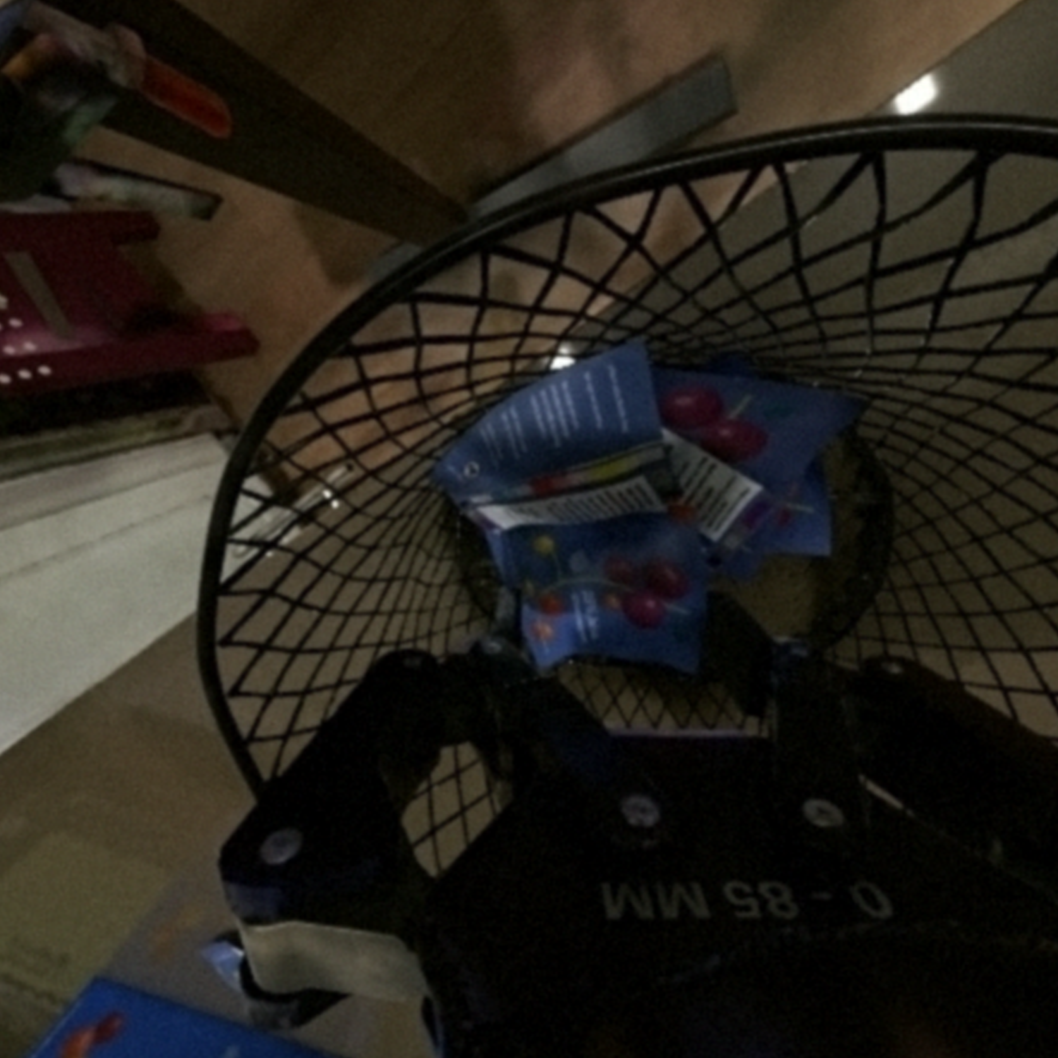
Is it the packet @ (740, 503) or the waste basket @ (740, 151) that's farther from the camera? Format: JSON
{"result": "packet"}
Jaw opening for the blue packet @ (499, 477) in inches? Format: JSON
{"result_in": 2.6}
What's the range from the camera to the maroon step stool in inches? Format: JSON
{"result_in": 32.6}
